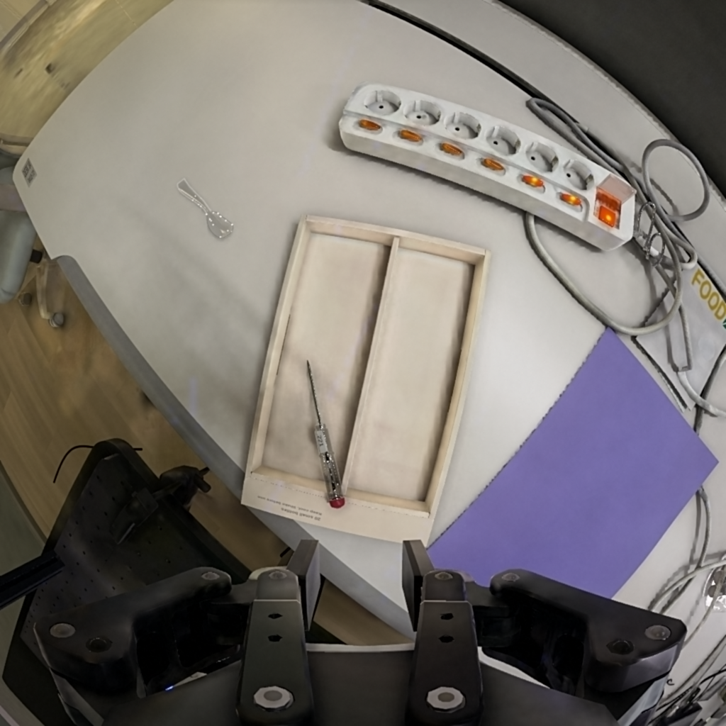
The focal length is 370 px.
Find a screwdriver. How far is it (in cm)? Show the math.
Position in the image: (327, 457)
Endpoints: (308, 373), (339, 508)
Size in pixels = sqrt((339 - 308)**2 + (508 - 373)**2) = 139 px
Physical size ~ 12.8 cm
Distance from the camera = focal length * physical size / size in pixels = 370 * 12.8 / 139 = 34.1 cm
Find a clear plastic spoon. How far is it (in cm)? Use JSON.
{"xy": [225, 226], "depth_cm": 36.2}
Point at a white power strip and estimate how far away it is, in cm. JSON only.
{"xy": [464, 155], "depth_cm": 30.9}
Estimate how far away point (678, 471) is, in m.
0.323
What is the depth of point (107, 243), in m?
0.375
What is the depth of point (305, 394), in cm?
35.4
